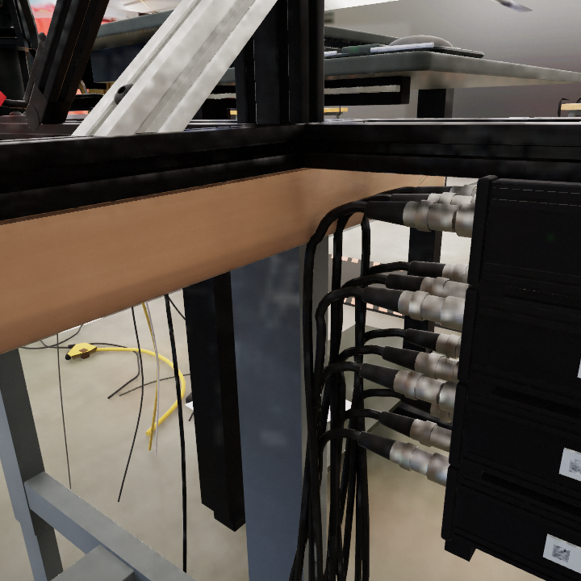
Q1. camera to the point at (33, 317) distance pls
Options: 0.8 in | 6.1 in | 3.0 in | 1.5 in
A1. 6.1 in

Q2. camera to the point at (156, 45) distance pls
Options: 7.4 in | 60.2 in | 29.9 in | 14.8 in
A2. 7.4 in

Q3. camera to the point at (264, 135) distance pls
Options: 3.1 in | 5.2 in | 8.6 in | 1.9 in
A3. 8.6 in

